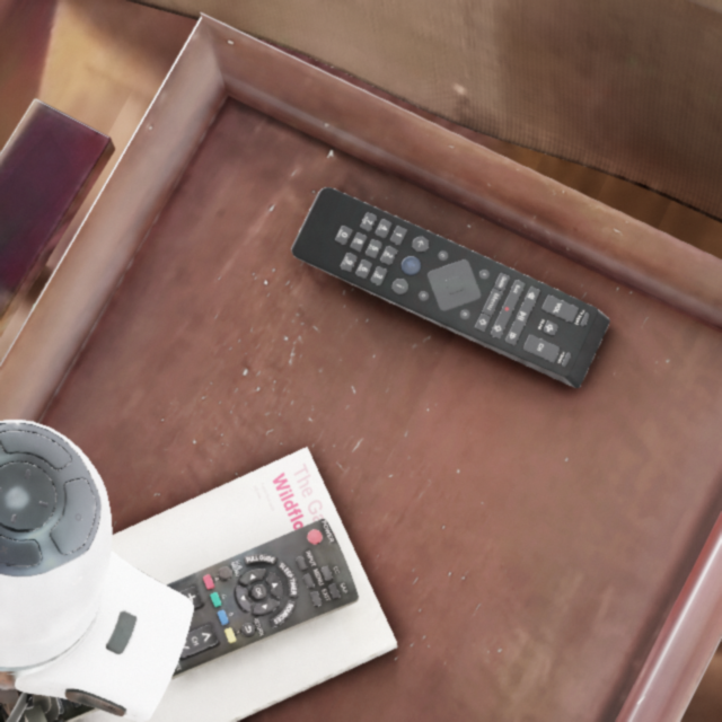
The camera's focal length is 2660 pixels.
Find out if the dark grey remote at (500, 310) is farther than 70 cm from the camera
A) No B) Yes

B)

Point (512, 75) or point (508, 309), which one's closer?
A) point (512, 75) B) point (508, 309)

B)

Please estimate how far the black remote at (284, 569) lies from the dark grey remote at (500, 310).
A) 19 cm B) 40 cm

A)

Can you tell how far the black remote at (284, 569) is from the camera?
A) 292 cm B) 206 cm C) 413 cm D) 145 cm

D)

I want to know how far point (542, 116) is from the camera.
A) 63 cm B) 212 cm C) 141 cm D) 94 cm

B)

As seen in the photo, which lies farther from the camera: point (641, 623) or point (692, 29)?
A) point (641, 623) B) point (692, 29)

B)

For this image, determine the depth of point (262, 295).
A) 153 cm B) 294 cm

A)

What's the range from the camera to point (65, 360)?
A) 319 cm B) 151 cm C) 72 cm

B)

